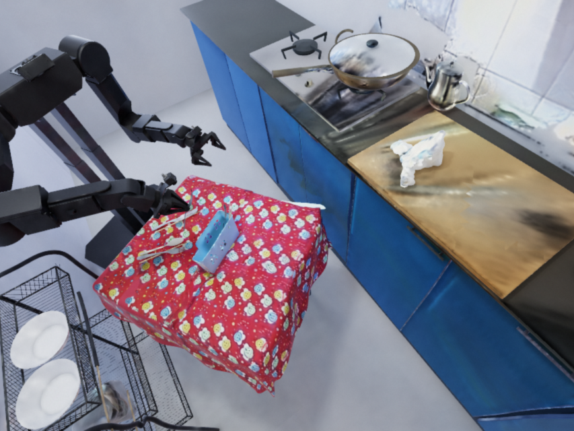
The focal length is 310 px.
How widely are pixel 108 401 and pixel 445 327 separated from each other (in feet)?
3.83

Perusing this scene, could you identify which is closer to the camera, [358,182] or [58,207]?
[58,207]

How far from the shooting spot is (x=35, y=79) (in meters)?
0.99

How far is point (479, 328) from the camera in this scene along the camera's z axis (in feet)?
3.13

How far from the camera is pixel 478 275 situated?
30.65 inches

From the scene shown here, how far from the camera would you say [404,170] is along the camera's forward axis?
0.96 meters

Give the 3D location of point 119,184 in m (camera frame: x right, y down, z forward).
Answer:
(-0.468, -0.088, 0.882)

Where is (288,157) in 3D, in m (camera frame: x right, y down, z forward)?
(0.012, -0.329, 1.753)

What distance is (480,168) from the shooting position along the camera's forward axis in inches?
38.01

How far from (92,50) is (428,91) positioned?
4.025ft

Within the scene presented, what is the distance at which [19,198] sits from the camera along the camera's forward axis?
787 mm

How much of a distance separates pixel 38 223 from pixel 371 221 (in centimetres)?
106.6

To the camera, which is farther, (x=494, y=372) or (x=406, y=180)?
(x=494, y=372)

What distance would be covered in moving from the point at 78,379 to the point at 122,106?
3.335 ft

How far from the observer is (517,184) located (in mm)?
916

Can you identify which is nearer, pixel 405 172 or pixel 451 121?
pixel 405 172

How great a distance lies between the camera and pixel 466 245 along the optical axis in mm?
825
